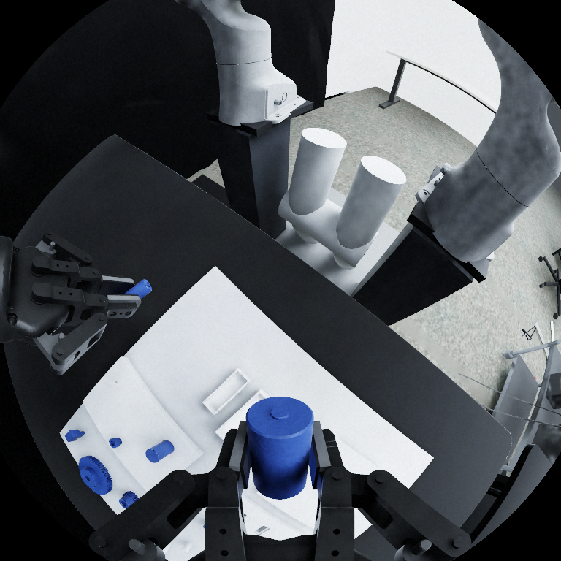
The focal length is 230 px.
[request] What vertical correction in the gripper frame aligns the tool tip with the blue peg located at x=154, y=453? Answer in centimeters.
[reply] down: 8 centimetres
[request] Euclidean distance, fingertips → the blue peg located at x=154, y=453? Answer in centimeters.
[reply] 15 centimetres
